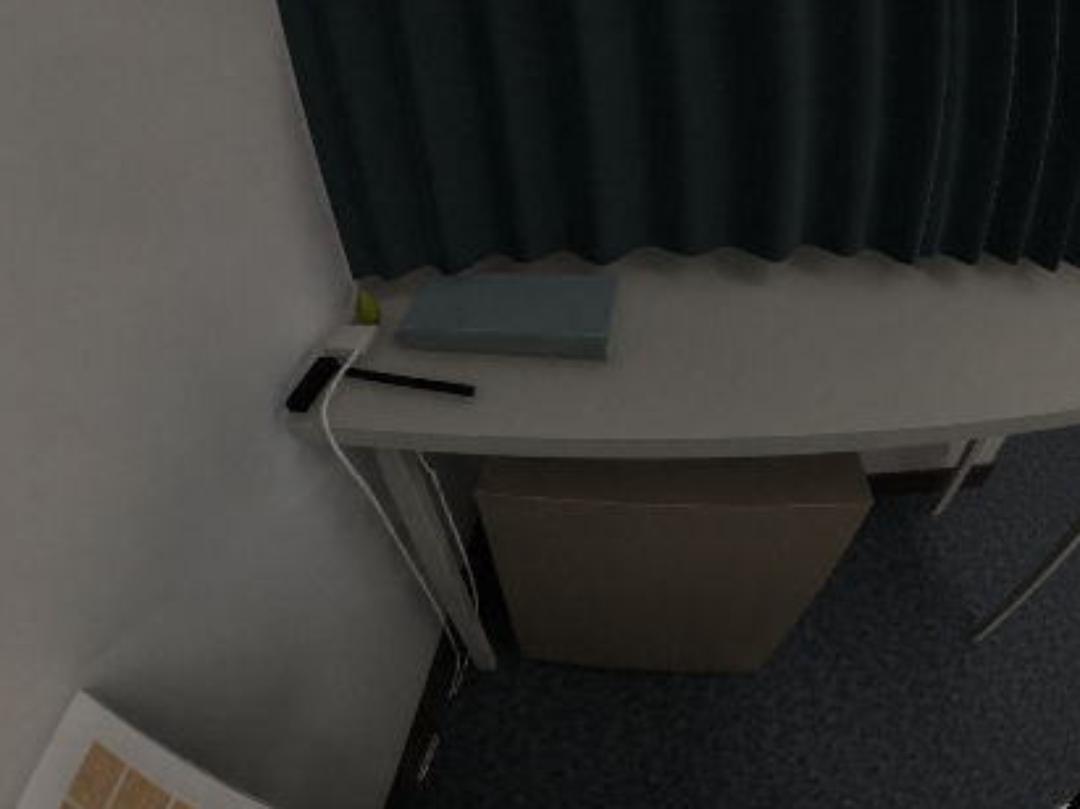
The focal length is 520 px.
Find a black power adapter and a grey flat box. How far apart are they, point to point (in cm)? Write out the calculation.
Black power adapter: pixel (311, 390), depth ≈ 47.5 cm
Grey flat box: pixel (592, 319), depth ≈ 46.2 cm
Offset in the image plane ≈ 26.8 cm
Depth offset = 47.5 - 46.2 = 1.3 cm
Distance = √(offset in the image plane² + depth offset²) = √(26.8² + 1.3²) = 26.8 cm
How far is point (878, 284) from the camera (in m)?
0.47
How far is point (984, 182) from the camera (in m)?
0.36
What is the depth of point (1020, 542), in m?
0.69
